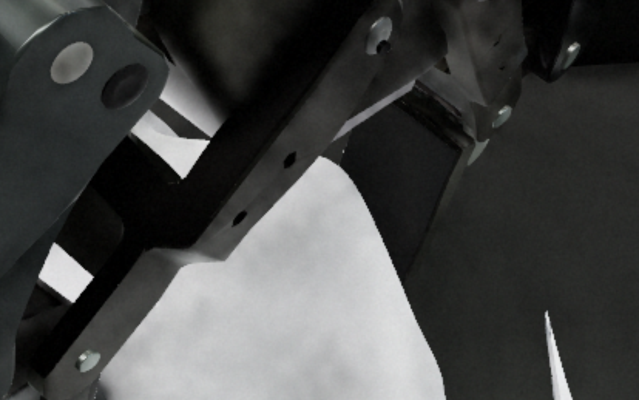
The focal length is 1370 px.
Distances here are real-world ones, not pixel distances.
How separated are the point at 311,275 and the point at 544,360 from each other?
9.2 centimetres

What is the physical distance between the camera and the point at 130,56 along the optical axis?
139mm

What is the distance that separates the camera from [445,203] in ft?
0.841

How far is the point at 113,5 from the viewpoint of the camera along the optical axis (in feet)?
0.484

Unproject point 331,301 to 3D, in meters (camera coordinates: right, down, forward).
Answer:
(0.002, 0.017, 0.231)

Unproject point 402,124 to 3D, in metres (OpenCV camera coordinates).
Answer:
(0.015, -0.014, 0.251)

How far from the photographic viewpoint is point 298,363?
22.7 centimetres

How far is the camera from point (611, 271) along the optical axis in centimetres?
31.7

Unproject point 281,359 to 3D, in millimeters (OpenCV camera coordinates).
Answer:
(-6, 26, 226)

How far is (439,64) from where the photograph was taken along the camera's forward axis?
0.221 m

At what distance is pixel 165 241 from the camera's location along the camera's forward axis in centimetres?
16.9

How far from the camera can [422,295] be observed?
1.018 feet

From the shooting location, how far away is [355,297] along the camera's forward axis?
0.233 metres
